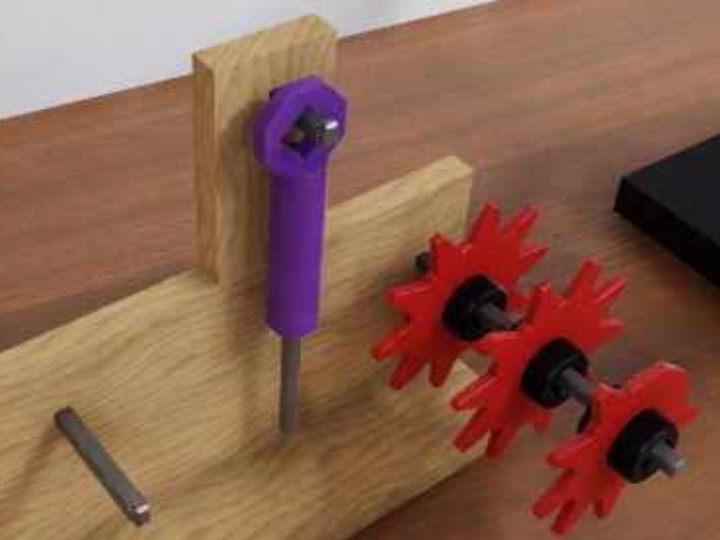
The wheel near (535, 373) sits 16.0 inches from the camera.
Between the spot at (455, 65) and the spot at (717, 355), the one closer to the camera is the spot at (717, 355).
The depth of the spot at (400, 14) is 28.8 inches.
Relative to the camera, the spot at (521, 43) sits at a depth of 28.6 inches.
